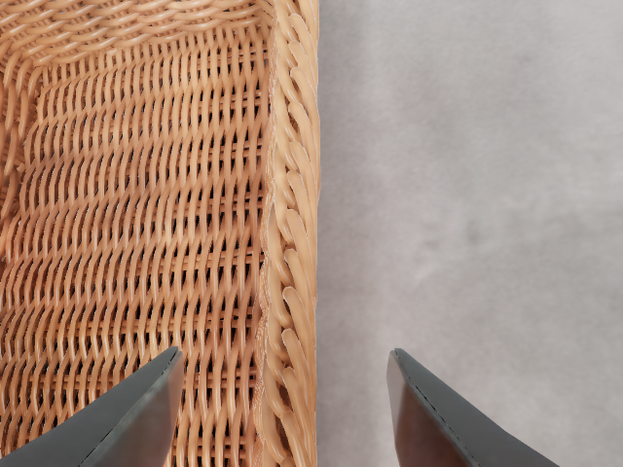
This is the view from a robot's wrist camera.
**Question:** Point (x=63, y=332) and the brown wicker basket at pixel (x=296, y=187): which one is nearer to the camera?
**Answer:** The brown wicker basket at pixel (x=296, y=187).

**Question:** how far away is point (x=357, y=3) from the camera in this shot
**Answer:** Roughly 23.2 cm.

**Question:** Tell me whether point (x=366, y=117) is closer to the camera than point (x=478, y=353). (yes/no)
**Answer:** No.

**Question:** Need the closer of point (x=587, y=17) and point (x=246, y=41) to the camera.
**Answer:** Point (x=587, y=17).

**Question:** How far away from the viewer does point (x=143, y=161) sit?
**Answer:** Roughly 22.6 cm.

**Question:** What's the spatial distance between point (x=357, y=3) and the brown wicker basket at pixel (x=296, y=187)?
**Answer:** Roughly 12.7 cm.

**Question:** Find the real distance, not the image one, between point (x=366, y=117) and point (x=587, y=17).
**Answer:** Roughly 9.1 cm.

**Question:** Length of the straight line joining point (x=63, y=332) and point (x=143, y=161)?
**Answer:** Roughly 7.8 cm.

